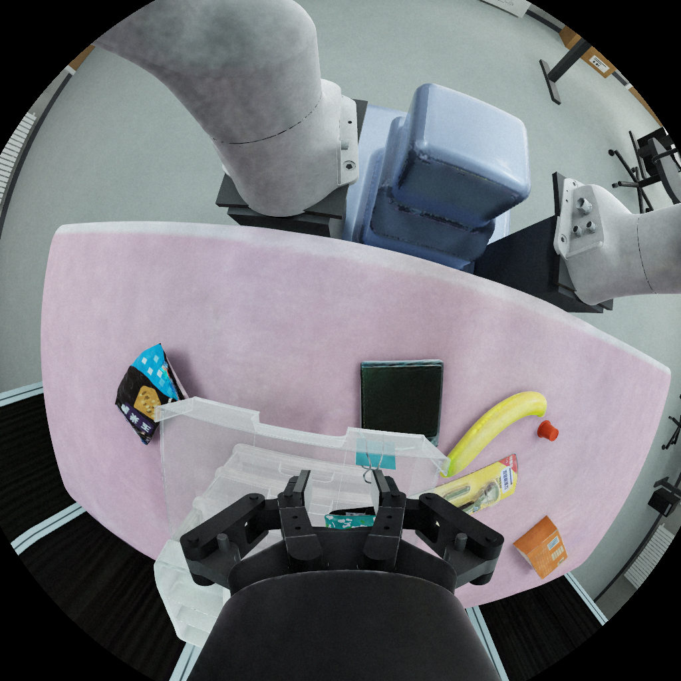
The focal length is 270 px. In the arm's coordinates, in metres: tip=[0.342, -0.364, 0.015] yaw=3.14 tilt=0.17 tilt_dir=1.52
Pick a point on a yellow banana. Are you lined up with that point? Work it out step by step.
Yellow banana: at (464, 447)
Where the gripper would land: (341, 459)
Offset right in the picture ≈ 0.163 m
Offset up in the picture ≈ -0.057 m (measured parallel to the ground, though from here the point appears above the landing spot)
Picture right, in the arm's axes = (cos(yaw), sin(yaw)) = (cos(3.14), sin(3.14)) = (-1.000, 0.002)
Picture up, in the arm's axes = (-sin(yaw), cos(yaw)) = (-0.002, -1.000)
Move = offset right × picture right + offset up × picture up = 0.163 × (-1.000, 0.002) + (-0.057) × (-0.002, -1.000) = (-0.163, 0.057) m
Target = tip + move = (0.342, -0.364) + (-0.163, 0.057) = (0.179, -0.307) m
Length of the move = √((-0.163)² + 0.057²) = 0.173 m
Lined up (within 0.02 m)? 0.173 ≥ 0.02, so no
